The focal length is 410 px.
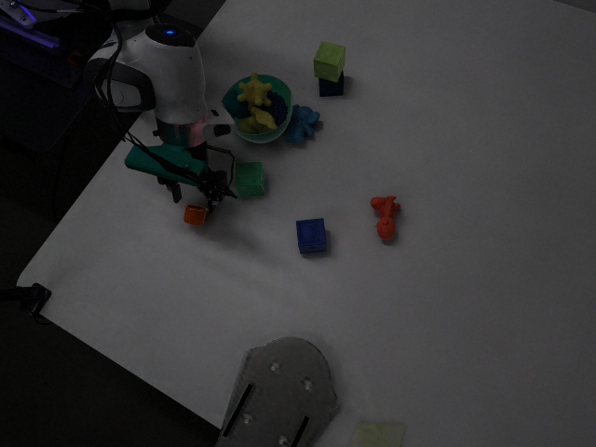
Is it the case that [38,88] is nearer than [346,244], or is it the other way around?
[346,244]

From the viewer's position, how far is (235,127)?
28.56 inches

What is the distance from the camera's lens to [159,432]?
130.4 cm

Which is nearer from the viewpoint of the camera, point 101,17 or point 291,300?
point 291,300

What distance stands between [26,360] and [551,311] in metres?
1.58

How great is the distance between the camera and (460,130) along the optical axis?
2.963 ft

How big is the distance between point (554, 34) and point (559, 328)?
68.7 cm

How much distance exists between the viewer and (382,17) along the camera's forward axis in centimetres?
102.7

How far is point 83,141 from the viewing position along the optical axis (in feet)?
5.58

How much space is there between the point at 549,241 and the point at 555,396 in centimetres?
28.4

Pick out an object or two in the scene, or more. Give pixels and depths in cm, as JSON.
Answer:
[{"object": "red toy", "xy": [387, 227], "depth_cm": 78.6}, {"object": "blue toy", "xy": [298, 129], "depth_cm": 88.8}, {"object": "blue cube", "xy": [309, 232], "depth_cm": 79.1}, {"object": "grey metal plate", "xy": [293, 386], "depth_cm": 73.3}, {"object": "yellow spiky toy", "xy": [257, 95], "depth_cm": 82.5}, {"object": "light green cube", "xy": [331, 57], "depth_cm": 86.4}]

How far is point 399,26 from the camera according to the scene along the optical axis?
1.01 meters

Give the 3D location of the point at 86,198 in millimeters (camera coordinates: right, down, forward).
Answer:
(-472, -55, 914)

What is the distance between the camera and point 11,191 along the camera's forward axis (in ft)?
5.40

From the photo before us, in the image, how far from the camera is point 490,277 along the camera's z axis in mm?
791

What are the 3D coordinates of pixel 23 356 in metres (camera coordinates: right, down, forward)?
(-0.947, 0.458, 1.418)

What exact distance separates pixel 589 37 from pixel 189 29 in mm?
1549

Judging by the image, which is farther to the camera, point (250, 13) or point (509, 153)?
point (250, 13)
